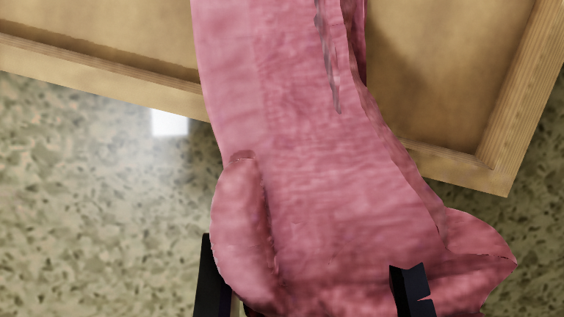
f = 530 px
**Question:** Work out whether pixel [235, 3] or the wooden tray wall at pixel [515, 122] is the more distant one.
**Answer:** The wooden tray wall at pixel [515, 122].

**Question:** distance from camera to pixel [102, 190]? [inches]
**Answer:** About 7.9in.

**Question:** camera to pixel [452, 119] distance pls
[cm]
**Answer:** Around 18.9cm.

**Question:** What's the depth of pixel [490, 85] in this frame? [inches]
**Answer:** Somewhere near 7.3in.

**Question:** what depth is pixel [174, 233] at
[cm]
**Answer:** Maybe 20.7cm.

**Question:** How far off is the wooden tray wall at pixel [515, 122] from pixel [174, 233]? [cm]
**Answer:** Straight line: 12.9cm.

